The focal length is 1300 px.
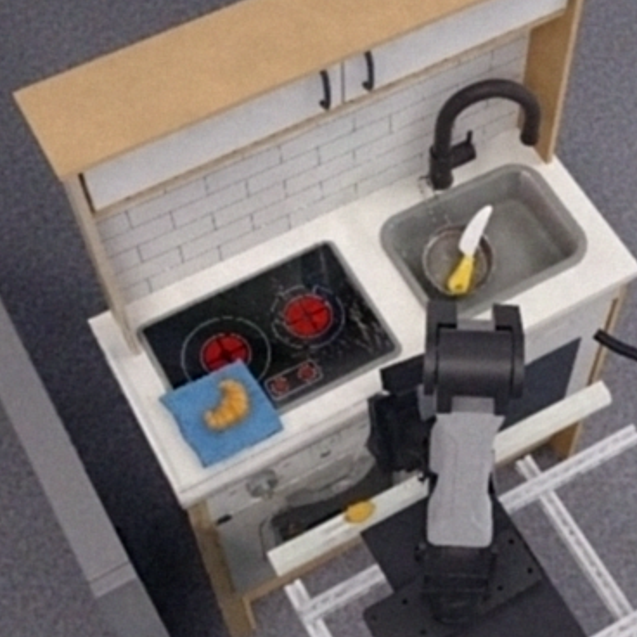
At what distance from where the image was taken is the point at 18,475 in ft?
7.40

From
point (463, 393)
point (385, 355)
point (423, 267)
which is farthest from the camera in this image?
point (423, 267)

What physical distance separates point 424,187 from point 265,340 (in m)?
0.31

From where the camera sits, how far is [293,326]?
1635 mm

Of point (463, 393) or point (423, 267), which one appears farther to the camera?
point (423, 267)

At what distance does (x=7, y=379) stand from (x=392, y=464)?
0.47m

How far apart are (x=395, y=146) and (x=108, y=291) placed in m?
0.43

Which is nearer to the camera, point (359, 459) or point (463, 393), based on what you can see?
point (463, 393)

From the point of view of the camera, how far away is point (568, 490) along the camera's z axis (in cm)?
219.2

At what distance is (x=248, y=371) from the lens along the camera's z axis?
62.66 inches

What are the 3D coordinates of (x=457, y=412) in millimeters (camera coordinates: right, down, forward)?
(128, 87, 1183)

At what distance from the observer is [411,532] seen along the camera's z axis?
4.893 feet

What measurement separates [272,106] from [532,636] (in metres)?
0.65

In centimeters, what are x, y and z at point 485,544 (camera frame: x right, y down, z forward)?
(17.0, 23.0, 130.5)

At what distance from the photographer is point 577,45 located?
105.44 inches

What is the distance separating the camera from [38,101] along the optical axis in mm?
1279

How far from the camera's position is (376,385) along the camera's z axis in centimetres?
159.4
